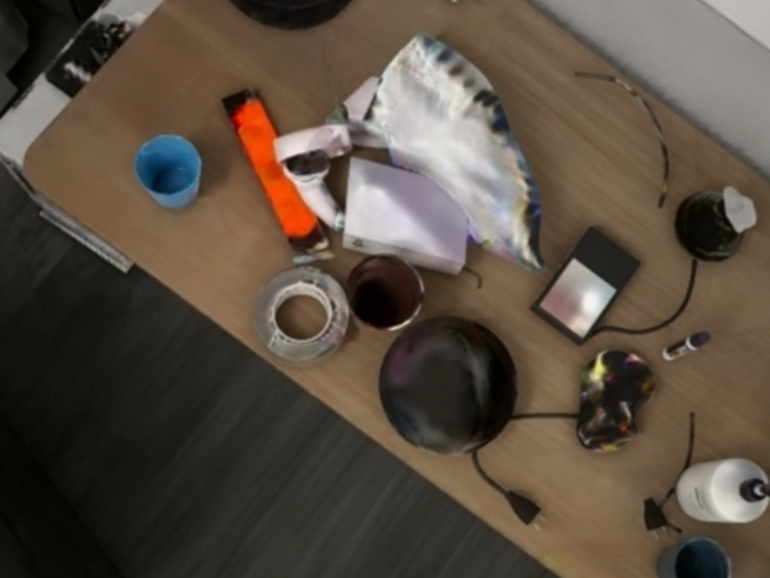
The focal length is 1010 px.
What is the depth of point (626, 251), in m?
1.354
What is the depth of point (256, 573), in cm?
189.6
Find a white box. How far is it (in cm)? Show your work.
Position in the image: (406, 228)
Opposite edges: (346, 201), (466, 231)
Apparent span = √((466 - 346)² + (231 - 201)²) = 124 px
Physical span ≈ 15.4 cm
Distance = focal length · physical span / apparent span = 1010 · 15.4 / 124 = 125.4 cm
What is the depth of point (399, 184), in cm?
125.9
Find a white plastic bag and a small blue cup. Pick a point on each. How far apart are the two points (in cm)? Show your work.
White plastic bag: pixel (474, 157), depth ≈ 125.0 cm
Small blue cup: pixel (178, 157), depth ≈ 126.3 cm
Offset in the image plane ≈ 37.0 cm
Depth offset = 126.3 - 125.0 = 1.3 cm
Straight-line distance = √(offset in the image plane² + depth offset²) = √(37.0² + 1.3²) = 37.0 cm
